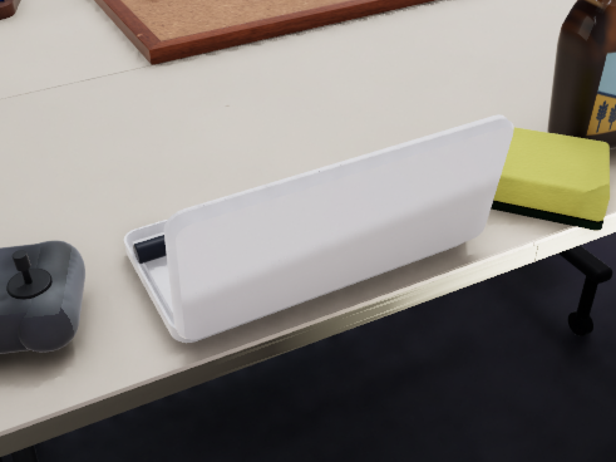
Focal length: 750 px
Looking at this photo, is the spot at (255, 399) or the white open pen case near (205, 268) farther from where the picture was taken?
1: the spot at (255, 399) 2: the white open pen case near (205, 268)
1
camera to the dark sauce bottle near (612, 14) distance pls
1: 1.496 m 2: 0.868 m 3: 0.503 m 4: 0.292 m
3
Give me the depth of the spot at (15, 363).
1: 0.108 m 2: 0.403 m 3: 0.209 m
2
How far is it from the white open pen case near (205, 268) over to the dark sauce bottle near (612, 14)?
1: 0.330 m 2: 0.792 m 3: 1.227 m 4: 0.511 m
1
